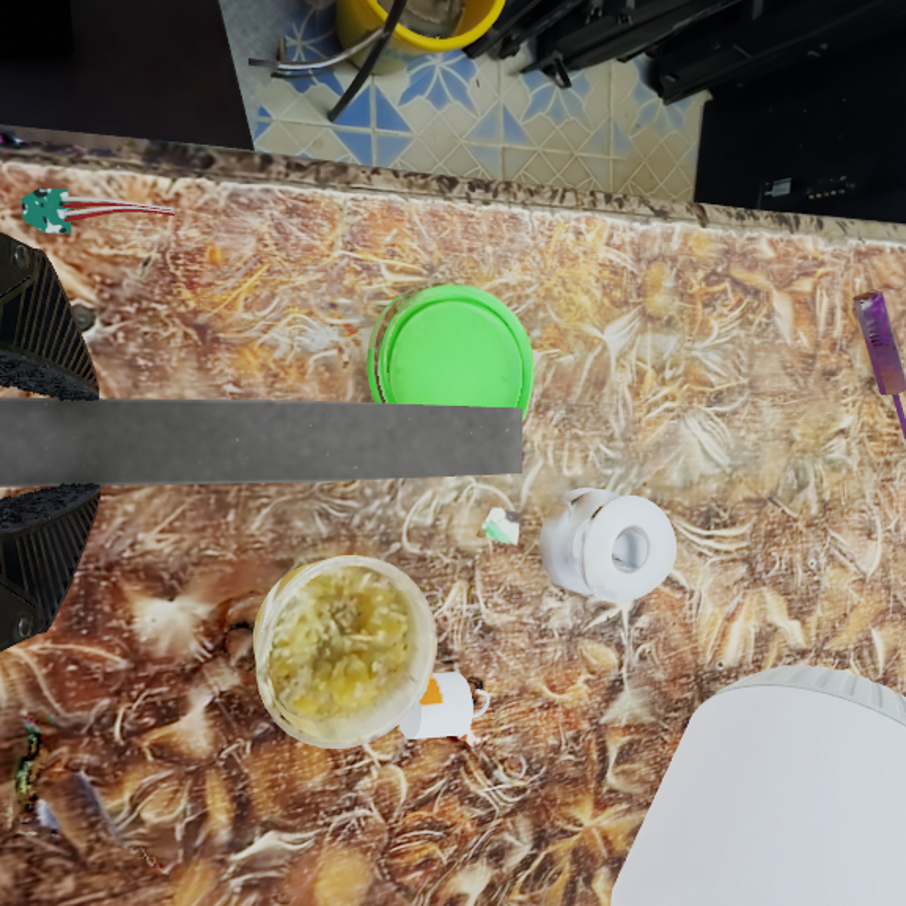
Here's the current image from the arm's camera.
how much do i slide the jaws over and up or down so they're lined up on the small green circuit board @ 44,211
1.2in left, 3.2in up
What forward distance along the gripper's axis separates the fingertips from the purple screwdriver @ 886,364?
8.7in
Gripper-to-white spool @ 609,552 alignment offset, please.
7.3in right, 1.9in down
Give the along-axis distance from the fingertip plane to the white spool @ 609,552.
4.5in
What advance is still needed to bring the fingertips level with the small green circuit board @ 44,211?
1.5in
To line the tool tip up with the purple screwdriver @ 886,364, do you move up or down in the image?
up
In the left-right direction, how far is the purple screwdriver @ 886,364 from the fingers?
14.7in right
